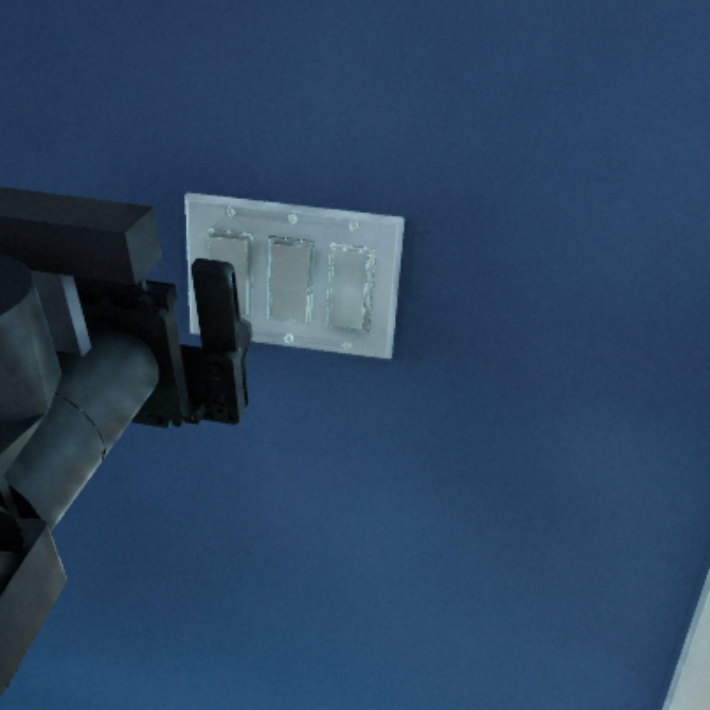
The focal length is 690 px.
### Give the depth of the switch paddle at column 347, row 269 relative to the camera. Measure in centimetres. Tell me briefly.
The depth is 51.1 centimetres.

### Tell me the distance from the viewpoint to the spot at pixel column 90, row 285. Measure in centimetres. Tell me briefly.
The camera is 35.5 centimetres from the spot at pixel column 90, row 285.

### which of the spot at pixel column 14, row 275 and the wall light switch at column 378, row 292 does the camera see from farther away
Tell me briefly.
The wall light switch at column 378, row 292, by depth.

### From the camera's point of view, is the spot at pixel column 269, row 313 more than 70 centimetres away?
No

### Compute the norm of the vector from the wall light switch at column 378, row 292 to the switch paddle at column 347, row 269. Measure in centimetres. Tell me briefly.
I'd say 2.9 centimetres.

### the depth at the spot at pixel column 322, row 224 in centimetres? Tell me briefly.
The depth is 50.0 centimetres.

